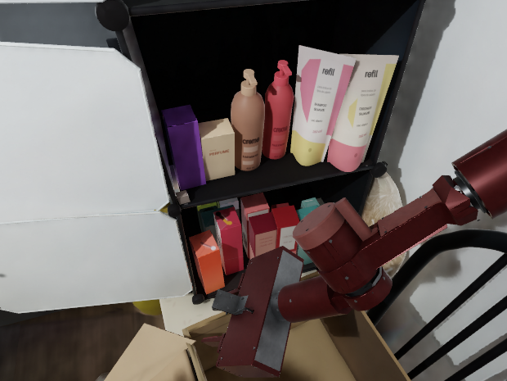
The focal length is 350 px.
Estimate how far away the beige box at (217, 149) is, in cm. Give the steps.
Physical size: about 5.9 cm
Edges: (202, 151), (234, 147)
Apparent size = sqrt((234 - 202)^2 + (151 - 147)^2) = 32 px
Depth = focal length * physical size / apparent size = 350 * 5.9 / 32 = 64.5 cm
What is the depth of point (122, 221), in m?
0.640
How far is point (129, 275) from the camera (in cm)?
75.6
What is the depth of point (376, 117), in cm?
66.9
